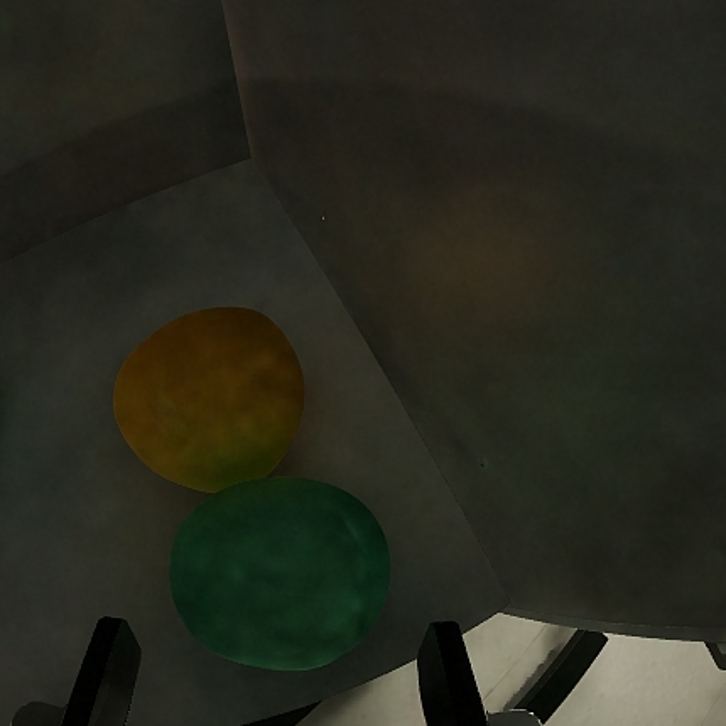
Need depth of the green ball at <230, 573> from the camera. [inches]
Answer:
3.5
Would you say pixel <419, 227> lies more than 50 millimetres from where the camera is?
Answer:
Yes
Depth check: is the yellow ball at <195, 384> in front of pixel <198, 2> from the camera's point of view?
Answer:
Yes
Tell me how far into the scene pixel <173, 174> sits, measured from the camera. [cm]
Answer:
22.6
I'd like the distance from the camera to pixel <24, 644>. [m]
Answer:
0.114
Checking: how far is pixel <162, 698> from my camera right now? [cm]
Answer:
11.7
